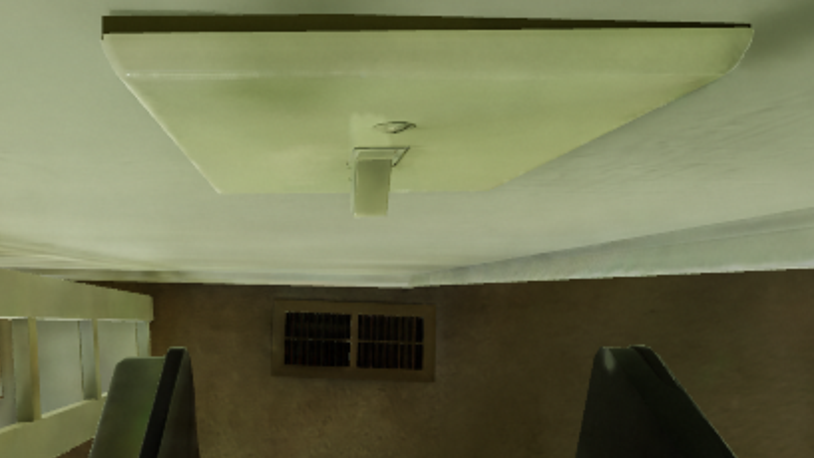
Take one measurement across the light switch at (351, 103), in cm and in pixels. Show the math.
Actual span ≈ 7.4 cm
Edges: (141, 103), (668, 103)
Span in the image = 668 - 141 = 527 px
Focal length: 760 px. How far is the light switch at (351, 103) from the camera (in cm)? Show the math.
Depth = focal length * actual span / span in the image = 760 * 7.4 / 527 = 10.7 cm
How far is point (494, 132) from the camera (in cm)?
12.7
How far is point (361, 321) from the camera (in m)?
1.33
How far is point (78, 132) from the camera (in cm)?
16.4
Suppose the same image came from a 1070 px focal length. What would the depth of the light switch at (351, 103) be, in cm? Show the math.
Depth = focal length * actual span / span in the image = 1070 * 7.4 / 527 = 15.0 cm
